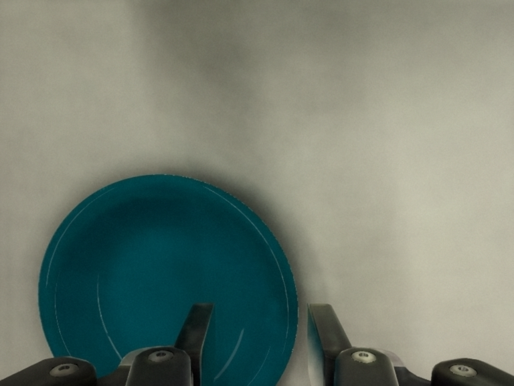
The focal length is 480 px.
The lateral move that lines the hand up with the point at (x=413, y=204) is 52 mm right.
In the end effector frame, the vertical misalignment between the approach axis and the point at (x=413, y=204) is 37 mm up.
The lateral offset of the point at (x=171, y=149) from the gripper fingertips is 33 mm left.
